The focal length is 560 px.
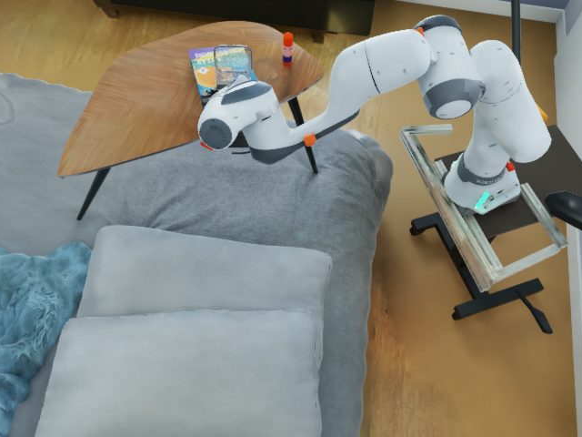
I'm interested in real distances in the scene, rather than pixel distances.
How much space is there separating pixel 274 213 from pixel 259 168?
0.192m

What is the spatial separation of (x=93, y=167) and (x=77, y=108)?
79.4 cm

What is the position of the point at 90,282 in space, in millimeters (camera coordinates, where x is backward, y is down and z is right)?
(-1644, 189, -590)

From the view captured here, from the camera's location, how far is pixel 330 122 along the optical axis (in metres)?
1.158

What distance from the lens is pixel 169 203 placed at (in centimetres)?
192.4

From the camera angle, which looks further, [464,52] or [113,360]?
[113,360]

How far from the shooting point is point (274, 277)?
1.616 m

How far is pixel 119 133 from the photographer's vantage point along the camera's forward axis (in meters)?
1.495

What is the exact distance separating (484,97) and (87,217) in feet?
4.359

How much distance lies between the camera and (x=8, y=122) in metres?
2.069

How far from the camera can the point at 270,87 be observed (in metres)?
1.171

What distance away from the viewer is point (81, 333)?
150.2 cm

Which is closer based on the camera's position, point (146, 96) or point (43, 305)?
point (146, 96)

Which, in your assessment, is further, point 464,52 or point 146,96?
point 146,96

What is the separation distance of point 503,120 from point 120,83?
1.026 m

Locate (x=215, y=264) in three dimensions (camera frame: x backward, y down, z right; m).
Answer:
(-1.626, 0.134, -0.218)

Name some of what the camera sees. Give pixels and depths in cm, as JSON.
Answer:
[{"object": "mesh pencil holder", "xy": [219, 85], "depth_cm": 144.2}]

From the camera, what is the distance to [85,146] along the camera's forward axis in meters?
1.471
